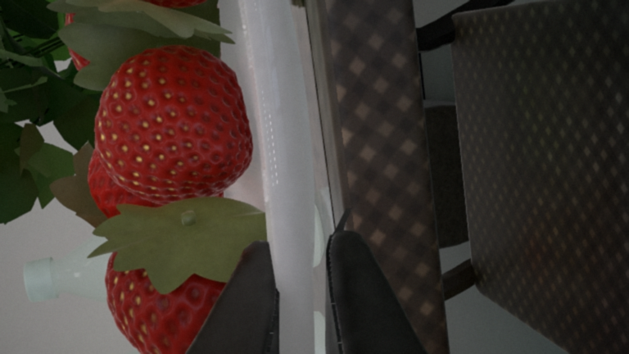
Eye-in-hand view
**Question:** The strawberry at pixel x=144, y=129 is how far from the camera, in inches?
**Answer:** 5.4in

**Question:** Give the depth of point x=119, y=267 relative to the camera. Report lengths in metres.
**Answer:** 0.115m

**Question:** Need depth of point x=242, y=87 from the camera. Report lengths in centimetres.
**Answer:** 14.5cm

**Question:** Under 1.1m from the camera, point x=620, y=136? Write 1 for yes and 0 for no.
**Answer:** 1

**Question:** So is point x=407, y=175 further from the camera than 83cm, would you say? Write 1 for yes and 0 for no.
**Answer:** 0

